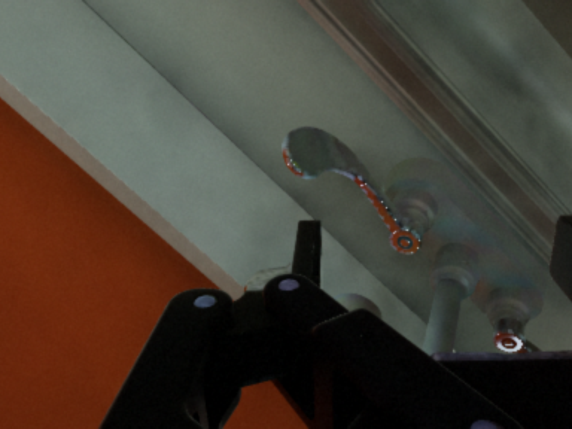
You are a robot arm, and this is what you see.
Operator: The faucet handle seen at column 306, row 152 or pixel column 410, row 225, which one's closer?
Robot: the faucet handle seen at column 306, row 152
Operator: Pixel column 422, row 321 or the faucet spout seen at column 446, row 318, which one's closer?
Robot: the faucet spout seen at column 446, row 318
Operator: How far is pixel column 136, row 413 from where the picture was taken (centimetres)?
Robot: 8.1 centimetres
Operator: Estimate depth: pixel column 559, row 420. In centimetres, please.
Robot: 7.7 centimetres
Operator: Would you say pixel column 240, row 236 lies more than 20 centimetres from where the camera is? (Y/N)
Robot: Y
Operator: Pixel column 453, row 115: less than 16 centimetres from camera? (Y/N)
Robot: N
